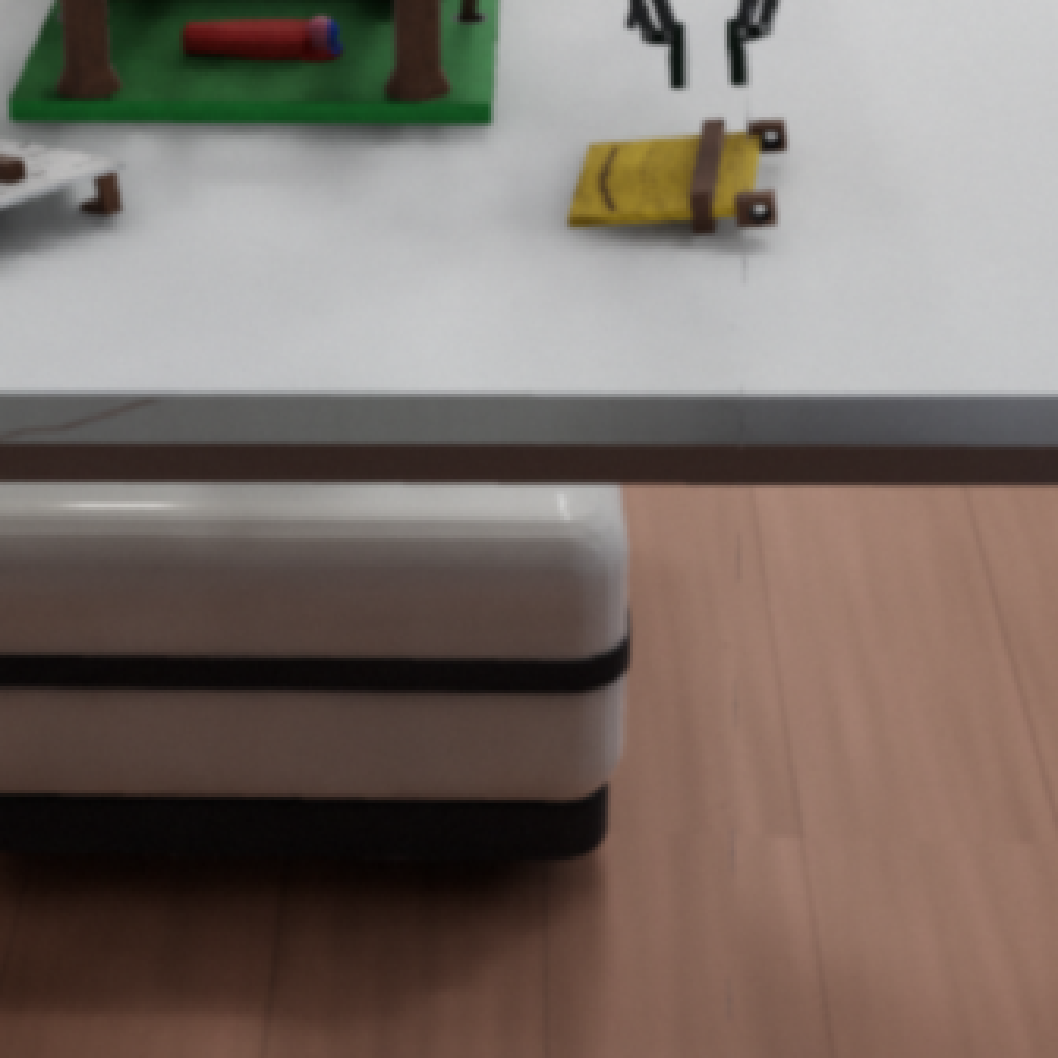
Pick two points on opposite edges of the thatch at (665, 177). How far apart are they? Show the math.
Physical size ≈ 8.6 cm
Opposite edges: (579, 177), (754, 177)
Size in pixels = 754 - 579 = 175 px
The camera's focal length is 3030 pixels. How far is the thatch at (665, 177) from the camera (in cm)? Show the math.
Depth = focal length × physical size / size in pixels = 3030 × 8.6 / 175 = 148.9 cm
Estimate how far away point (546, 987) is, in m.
2.071
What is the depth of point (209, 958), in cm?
211.1
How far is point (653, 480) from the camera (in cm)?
133.1
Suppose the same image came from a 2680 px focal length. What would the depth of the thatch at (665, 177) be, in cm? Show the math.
Depth = focal length × physical size / size in pixels = 2680 × 8.6 / 175 = 131.7 cm
